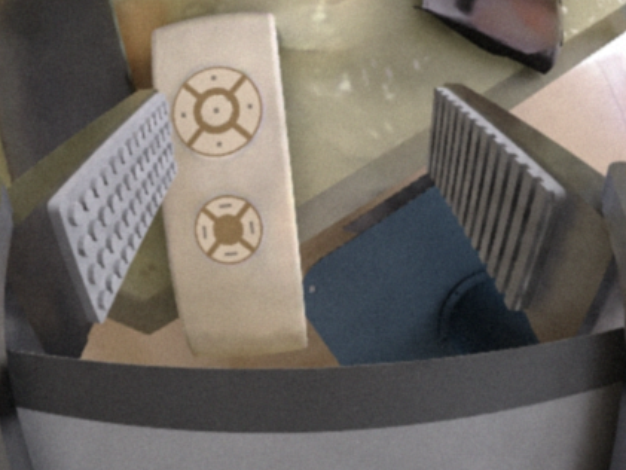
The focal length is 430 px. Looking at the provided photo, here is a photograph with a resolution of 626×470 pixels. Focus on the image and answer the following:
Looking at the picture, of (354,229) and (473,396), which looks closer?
(473,396)

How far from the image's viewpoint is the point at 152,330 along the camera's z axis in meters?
0.180

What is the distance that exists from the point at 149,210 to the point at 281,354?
973 mm

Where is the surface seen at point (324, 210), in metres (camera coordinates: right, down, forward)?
(0.005, -0.010, 0.174)

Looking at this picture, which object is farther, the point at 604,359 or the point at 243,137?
the point at 243,137

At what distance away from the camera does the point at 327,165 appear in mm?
170

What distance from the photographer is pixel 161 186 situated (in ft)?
0.293

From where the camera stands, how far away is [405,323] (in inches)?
28.80

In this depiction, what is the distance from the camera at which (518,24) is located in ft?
0.510

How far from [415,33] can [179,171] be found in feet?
0.363

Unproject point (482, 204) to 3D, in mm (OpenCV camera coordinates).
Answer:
(30, -5, 73)

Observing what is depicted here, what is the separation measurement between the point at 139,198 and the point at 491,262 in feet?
0.213

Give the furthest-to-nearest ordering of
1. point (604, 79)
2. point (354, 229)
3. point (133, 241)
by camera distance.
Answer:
point (604, 79)
point (354, 229)
point (133, 241)

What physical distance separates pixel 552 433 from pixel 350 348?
2.420 feet

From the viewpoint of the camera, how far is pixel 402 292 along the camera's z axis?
0.721 meters

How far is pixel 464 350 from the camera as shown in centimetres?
65.2

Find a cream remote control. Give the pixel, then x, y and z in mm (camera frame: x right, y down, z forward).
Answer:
[235, 292], at (-28, 21, 154)

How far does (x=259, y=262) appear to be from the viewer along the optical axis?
153mm
